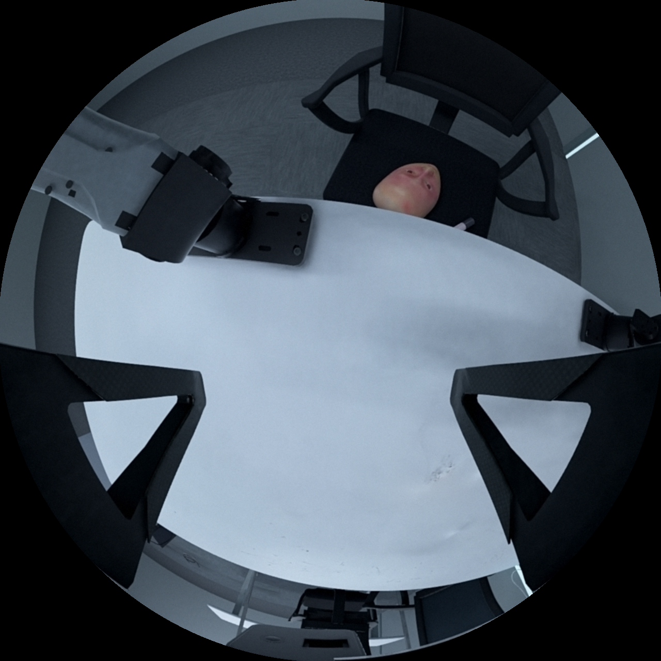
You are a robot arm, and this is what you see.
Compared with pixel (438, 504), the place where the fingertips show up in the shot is higher.
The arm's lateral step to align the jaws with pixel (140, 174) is 10.2 centimetres to the left.
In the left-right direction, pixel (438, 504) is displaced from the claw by 16.9 centimetres to the right.
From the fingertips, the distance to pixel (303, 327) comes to 17.4 centimetres.
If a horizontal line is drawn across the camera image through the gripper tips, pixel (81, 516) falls below it.
